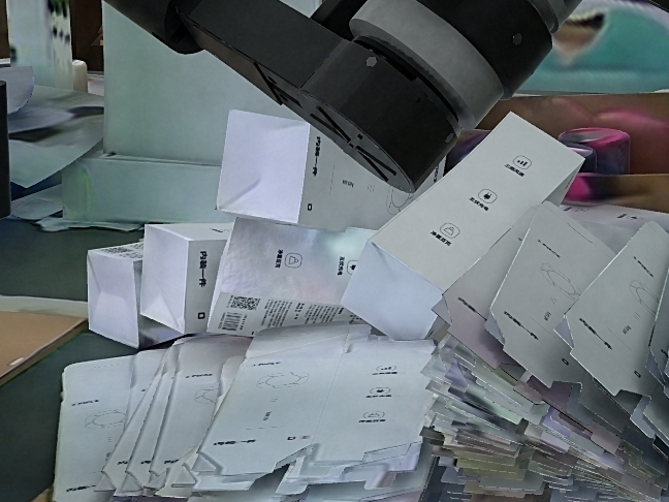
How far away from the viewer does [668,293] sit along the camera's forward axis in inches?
46.75

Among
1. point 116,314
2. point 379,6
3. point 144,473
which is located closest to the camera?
point 379,6

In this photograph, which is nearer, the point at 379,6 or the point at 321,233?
the point at 379,6

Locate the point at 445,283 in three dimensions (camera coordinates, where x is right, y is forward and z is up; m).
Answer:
(0.067, 1.245, -0.020)

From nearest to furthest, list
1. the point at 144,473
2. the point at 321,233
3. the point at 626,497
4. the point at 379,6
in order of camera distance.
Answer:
the point at 379,6
the point at 626,497
the point at 144,473
the point at 321,233

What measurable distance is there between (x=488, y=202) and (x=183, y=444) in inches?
10.33

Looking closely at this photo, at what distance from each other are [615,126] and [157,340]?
55.9 centimetres

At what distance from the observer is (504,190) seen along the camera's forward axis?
1310mm

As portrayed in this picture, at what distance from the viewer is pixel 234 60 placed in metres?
0.999

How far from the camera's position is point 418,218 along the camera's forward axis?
1275 millimetres

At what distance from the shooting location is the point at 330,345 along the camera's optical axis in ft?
4.177

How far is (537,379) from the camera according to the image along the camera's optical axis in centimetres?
107.1

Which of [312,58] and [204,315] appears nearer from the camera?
[312,58]

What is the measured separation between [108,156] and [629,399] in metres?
0.801

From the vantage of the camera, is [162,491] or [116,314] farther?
[116,314]

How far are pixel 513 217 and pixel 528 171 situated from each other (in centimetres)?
4.5

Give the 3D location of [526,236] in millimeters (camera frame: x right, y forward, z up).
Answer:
(115, 1230, 9)

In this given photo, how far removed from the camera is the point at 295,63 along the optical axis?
3.160 ft

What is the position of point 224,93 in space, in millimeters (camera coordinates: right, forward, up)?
(-92, 1725, 132)

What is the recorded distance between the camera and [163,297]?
4.550ft

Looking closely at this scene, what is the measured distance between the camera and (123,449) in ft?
3.915

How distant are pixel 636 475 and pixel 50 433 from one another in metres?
0.396

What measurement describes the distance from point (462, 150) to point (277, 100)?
76.5 cm
